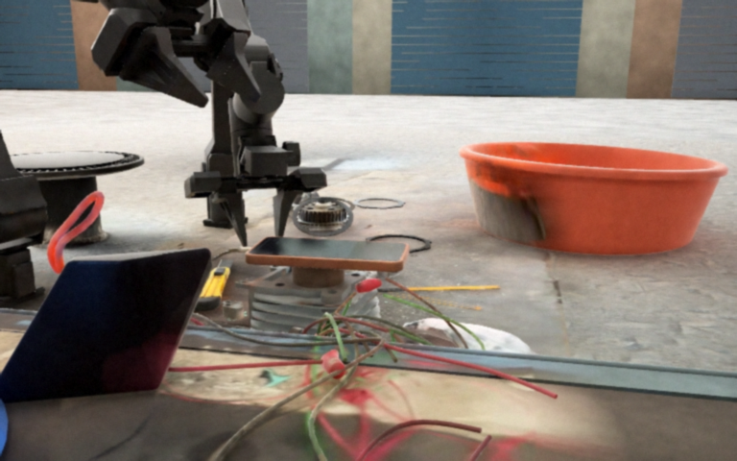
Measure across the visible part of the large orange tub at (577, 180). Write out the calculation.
True span ≈ 39.6 cm
Edges: (470, 191), (706, 207)
Span in pixels = √((706 − 470)² + (207 − 191)²) = 237 px
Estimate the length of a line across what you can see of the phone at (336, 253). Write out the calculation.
True span ≈ 17.1 cm
Edges: (248, 250), (406, 257)
Span in pixels = √((406 − 248)² + (257 − 250)²) = 158 px
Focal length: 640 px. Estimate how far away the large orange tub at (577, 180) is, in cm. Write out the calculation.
Depth = focal length × true span ÷ span in pixels = 640 × 39.6 ÷ 237 = 106.9 cm
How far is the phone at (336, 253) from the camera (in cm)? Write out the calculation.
Depth = focal length × true span ÷ span in pixels = 640 × 17.1 ÷ 158 = 69.3 cm
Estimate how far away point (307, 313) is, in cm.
67.3
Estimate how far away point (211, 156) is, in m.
1.160
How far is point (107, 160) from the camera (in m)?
1.105
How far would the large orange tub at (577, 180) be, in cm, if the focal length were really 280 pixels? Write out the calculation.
Depth = focal length × true span ÷ span in pixels = 280 × 39.6 ÷ 237 = 46.8 cm
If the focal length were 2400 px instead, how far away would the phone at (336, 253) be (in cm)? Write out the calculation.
Depth = focal length × true span ÷ span in pixels = 2400 × 17.1 ÷ 158 = 259.7 cm
